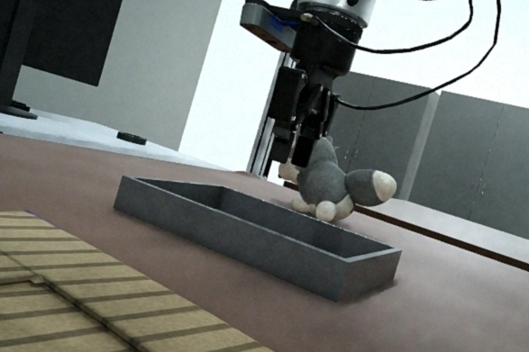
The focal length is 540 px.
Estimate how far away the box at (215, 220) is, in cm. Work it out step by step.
Physical size ≈ 31.9 cm
Endpoints: (118, 186), (385, 282)
Size in the image = √((385 - 118)² + (282 - 186)²) = 284 px
Distance from the camera = focal length · physical size / size in the image = 540 · 31.9 / 284 = 60.7 cm
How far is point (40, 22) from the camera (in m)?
1.46
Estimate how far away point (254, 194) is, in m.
1.17
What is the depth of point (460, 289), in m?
0.75
